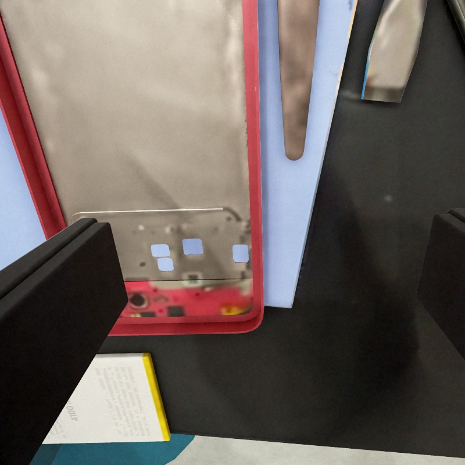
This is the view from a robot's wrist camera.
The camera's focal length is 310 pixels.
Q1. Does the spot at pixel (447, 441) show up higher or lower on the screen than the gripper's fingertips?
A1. lower

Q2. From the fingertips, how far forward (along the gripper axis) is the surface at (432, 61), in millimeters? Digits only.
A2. 42

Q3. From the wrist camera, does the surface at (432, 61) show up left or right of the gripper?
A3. right

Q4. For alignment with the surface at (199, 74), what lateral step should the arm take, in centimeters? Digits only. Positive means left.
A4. 2.0

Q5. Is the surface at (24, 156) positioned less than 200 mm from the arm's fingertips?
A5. yes

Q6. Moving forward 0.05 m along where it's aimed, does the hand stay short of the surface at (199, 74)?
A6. no

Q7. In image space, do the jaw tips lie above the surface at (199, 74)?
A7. no

